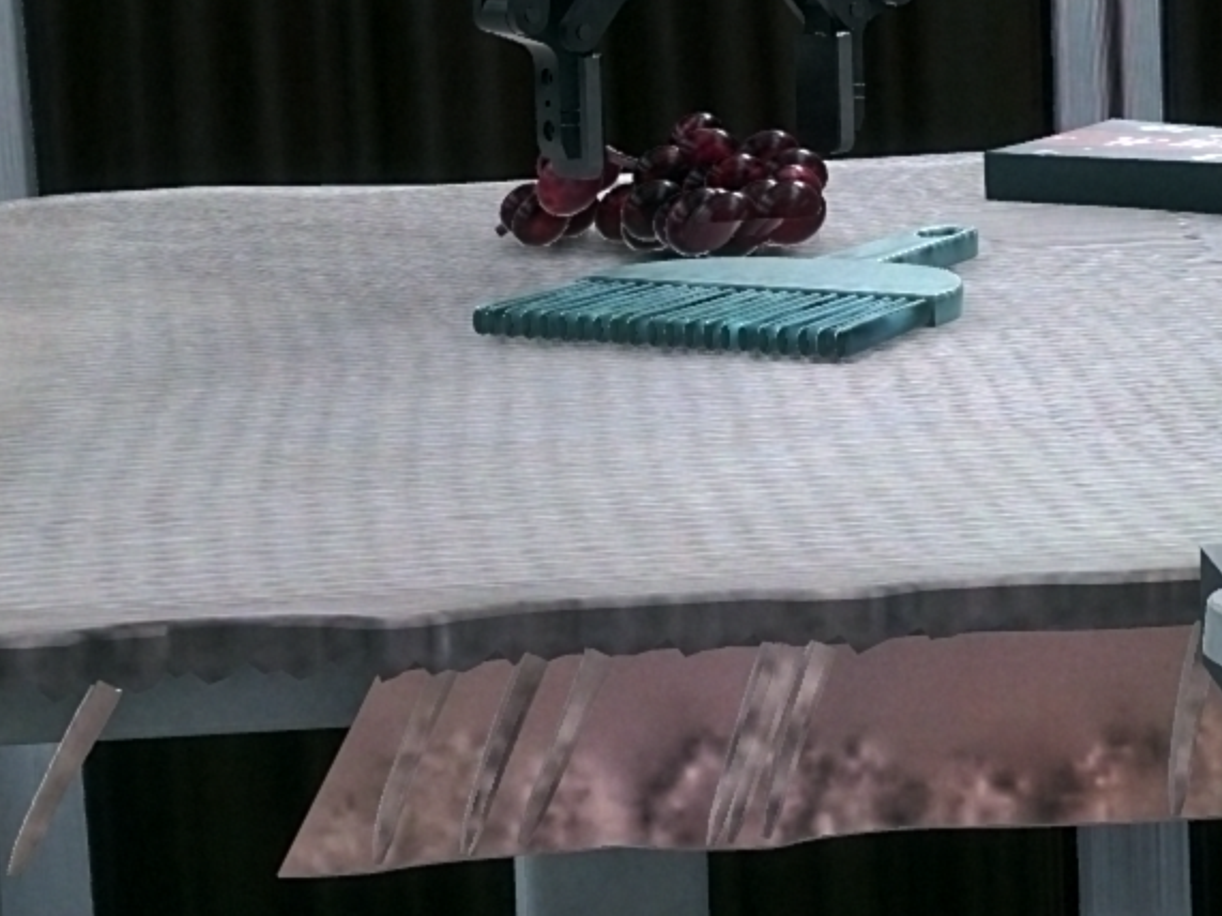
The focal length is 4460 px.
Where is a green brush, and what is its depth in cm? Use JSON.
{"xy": [660, 302], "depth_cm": 124.1}
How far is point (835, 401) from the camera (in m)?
1.130
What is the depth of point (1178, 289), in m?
1.293
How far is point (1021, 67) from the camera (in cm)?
187.4
